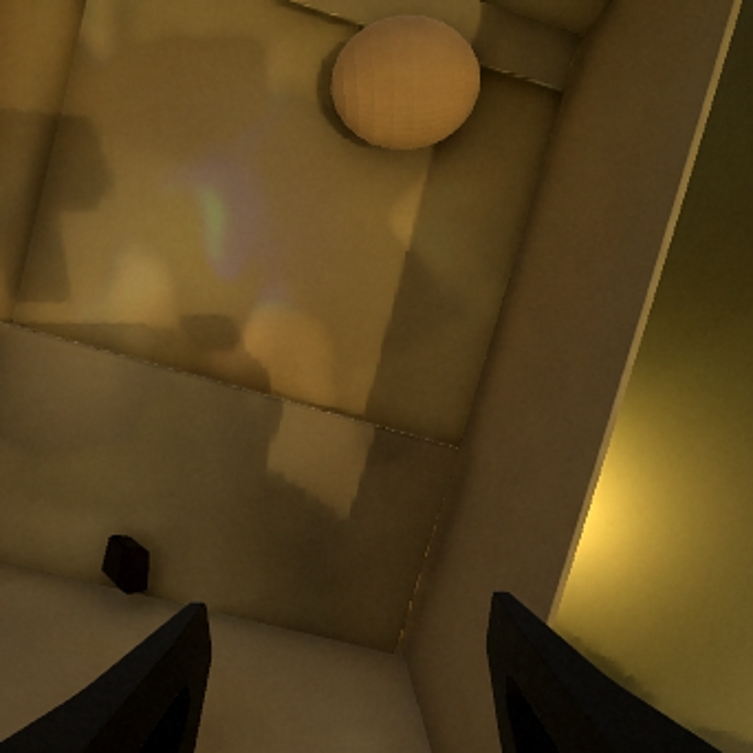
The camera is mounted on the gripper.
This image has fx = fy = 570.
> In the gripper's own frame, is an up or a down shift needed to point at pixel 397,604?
Down.
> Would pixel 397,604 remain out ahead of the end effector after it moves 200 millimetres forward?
No.
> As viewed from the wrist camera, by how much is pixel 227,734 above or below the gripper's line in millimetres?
Down: 84 millimetres.
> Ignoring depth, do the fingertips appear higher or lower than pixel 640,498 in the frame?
Lower.
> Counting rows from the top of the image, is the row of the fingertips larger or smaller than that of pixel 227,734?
Smaller.
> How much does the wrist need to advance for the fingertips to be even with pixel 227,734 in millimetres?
Approx. 37 millimetres.
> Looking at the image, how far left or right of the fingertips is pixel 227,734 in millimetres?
Left: 40 millimetres.
